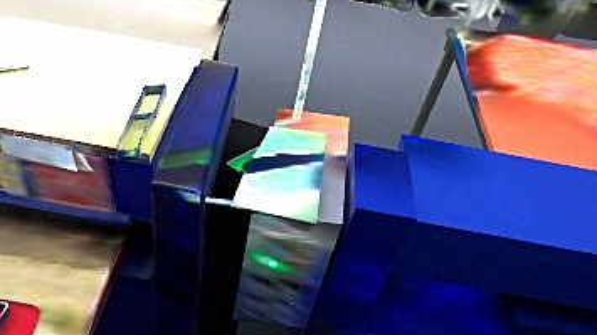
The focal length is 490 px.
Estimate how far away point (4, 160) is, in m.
1.191
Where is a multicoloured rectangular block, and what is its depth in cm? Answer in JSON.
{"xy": [298, 174], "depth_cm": 123.8}
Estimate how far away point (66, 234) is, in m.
1.363
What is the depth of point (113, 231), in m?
1.394
